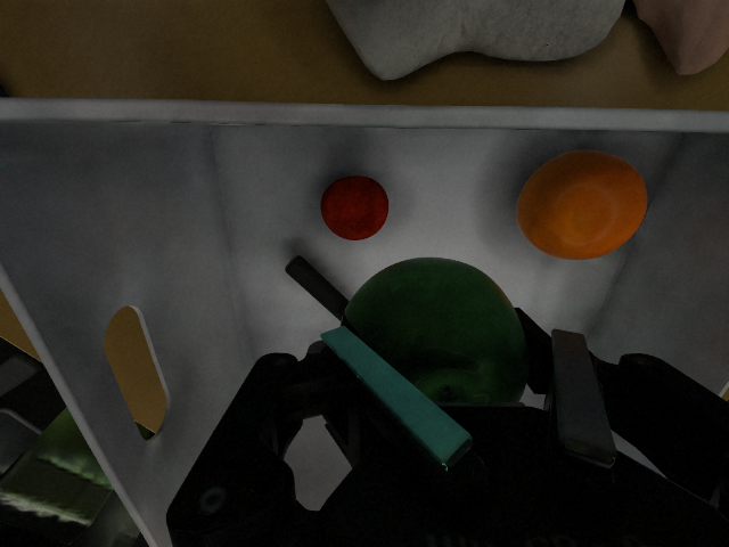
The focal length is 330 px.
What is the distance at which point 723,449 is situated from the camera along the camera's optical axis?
0.083 m

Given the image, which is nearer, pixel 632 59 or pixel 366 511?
pixel 366 511

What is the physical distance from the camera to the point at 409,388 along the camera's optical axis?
85 millimetres

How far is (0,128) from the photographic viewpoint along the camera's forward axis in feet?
0.337

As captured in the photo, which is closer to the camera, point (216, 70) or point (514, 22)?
point (514, 22)

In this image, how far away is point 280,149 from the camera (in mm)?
250

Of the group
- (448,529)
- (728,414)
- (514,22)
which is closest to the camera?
(448,529)

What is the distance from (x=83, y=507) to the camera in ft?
1.974

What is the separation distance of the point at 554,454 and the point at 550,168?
0.659 ft

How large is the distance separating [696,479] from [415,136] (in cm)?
22.6

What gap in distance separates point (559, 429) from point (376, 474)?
4.2 centimetres

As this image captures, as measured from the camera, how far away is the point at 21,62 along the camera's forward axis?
0.743 ft

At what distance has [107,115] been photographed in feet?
0.300

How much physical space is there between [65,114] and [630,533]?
0.537 ft

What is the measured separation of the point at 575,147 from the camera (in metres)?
0.247

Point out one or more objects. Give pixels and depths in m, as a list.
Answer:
- orange fruit (576, 194): 0.204 m
- red tomato (344, 198): 0.221 m

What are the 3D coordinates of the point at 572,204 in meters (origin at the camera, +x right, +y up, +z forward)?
(0.130, 0.043, 0.207)

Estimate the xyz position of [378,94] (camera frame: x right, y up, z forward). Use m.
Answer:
(0.010, 0.126, 0.233)
